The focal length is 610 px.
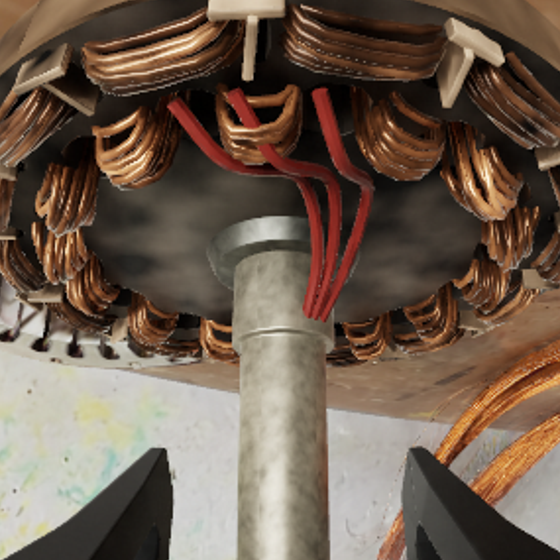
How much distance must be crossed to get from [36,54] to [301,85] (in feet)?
0.122

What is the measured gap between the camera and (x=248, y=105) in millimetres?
77

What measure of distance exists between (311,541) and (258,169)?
0.061 m

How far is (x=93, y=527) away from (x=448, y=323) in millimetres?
98

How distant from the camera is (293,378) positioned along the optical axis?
10.7cm

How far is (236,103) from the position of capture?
0.250 feet

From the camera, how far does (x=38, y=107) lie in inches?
3.09

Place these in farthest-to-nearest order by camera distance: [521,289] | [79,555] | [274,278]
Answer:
[521,289] → [274,278] → [79,555]

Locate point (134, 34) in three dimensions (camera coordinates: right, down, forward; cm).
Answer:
(-1.8, -3.0, 7.0)

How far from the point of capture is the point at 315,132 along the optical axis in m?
0.090

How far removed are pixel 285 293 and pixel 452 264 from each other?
1.62 inches

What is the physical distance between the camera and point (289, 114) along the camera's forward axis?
0.258 ft

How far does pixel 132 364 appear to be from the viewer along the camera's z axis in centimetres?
23.8

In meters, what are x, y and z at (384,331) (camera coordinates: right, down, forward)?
(0.027, 0.014, 0.157)

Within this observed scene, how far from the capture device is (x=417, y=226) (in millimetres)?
115

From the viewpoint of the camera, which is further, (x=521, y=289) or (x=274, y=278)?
(x=521, y=289)

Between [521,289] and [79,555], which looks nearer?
[79,555]
